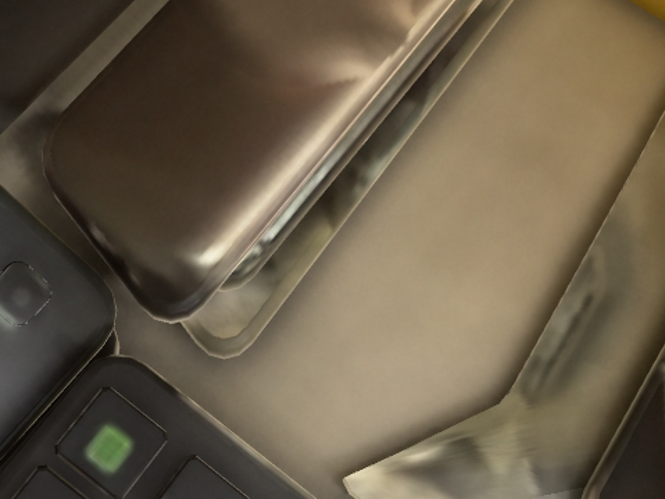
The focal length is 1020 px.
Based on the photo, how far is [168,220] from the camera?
8.65 inches

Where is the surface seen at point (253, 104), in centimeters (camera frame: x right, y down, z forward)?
(-1.8, -3.2, 23.0)

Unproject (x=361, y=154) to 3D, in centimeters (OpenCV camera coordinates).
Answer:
(0.7, -2.4, 25.6)

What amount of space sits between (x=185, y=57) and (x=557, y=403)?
0.389 ft

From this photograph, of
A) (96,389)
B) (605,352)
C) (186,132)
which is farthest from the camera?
(605,352)

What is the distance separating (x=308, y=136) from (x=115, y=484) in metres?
0.09

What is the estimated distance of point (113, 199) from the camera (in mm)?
220

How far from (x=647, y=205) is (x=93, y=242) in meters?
0.14

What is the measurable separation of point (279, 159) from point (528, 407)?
0.08m

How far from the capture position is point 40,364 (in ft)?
0.71

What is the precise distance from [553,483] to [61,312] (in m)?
0.12

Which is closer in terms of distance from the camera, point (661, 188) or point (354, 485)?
point (354, 485)

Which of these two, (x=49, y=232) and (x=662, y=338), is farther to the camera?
(x=662, y=338)

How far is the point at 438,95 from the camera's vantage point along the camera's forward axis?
0.875 feet

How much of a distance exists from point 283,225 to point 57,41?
66 millimetres

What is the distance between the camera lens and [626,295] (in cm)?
25.4

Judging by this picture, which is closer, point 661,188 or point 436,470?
point 436,470

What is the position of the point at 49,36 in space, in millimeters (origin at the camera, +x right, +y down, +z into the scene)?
(-63, -48, 229)

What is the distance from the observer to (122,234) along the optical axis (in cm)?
21.8

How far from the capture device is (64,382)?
0.721 ft

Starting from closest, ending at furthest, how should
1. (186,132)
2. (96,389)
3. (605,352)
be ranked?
(96,389) < (186,132) < (605,352)

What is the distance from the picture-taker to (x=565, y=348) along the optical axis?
249 millimetres

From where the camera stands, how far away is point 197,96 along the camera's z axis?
230 millimetres
